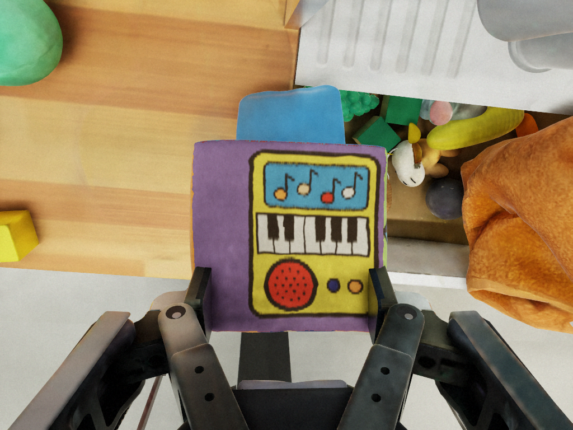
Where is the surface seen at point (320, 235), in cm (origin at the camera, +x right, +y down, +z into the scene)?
(1.3, 0.8, 15.8)

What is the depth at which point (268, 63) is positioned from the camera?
27.6cm

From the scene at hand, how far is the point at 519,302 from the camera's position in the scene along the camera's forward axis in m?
0.348

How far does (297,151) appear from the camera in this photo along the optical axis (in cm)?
15.5

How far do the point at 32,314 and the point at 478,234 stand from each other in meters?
1.077

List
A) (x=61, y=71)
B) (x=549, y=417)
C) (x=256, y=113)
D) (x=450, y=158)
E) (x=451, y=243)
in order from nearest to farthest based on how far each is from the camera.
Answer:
(x=549, y=417) < (x=256, y=113) < (x=61, y=71) < (x=450, y=158) < (x=451, y=243)

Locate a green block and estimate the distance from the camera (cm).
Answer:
(378,136), 37.2 cm

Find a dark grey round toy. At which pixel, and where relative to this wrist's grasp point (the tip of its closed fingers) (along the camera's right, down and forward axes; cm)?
[445, 194], offset (14.7, -4.1, 19.7)

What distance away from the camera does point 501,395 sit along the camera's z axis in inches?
4.26

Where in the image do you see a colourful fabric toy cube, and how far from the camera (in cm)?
[307,201], 15.7 cm

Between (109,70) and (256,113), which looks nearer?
(256,113)

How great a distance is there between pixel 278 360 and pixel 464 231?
371 mm

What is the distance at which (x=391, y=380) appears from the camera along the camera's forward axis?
0.346 ft

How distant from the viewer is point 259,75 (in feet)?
0.913

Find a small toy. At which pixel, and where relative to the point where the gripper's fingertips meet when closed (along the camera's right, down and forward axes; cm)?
(405, 162), offset (10.7, -6.9, 18.4)

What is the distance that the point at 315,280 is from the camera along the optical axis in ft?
0.521

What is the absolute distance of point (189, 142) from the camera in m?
0.295

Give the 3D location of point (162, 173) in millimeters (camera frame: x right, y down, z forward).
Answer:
(-92, -31, 303)

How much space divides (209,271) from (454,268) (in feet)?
0.960

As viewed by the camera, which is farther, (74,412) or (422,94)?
(422,94)

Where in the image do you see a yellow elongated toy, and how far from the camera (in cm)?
[473,134], 36.3 cm

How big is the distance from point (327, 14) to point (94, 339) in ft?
0.774
